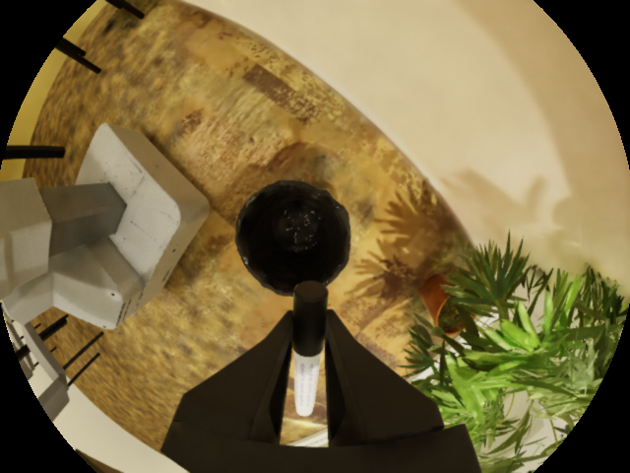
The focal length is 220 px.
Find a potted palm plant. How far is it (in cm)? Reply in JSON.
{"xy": [470, 401], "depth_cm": 20.9}
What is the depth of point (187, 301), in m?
0.80
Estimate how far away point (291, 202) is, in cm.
69.3
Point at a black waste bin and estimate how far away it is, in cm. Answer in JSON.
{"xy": [291, 237], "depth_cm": 73.0}
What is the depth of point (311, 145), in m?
0.69
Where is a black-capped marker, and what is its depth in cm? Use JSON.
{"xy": [305, 385], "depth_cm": 12.0}
